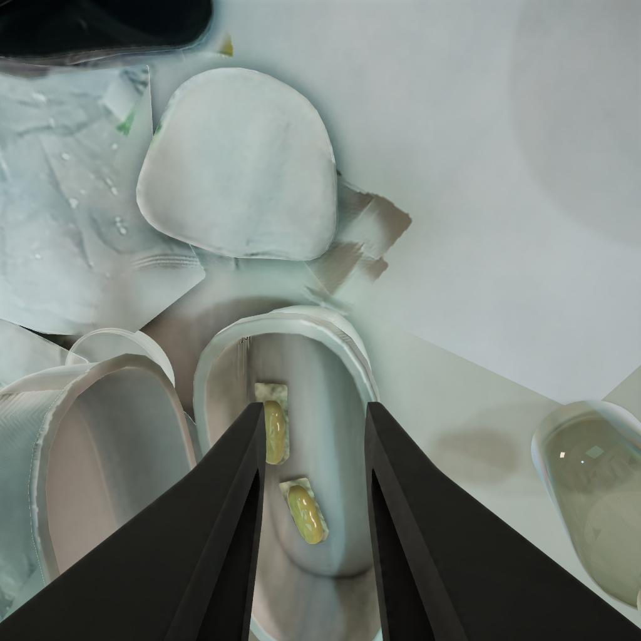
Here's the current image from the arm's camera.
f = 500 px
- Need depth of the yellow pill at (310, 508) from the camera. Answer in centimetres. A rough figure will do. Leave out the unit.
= 22
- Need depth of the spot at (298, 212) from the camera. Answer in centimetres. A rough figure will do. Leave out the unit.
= 18
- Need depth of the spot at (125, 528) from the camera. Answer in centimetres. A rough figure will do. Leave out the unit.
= 6
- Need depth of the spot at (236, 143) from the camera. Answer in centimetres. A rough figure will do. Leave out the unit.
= 16
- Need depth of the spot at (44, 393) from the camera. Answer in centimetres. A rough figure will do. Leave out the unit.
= 13
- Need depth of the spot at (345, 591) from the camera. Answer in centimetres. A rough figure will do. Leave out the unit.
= 23
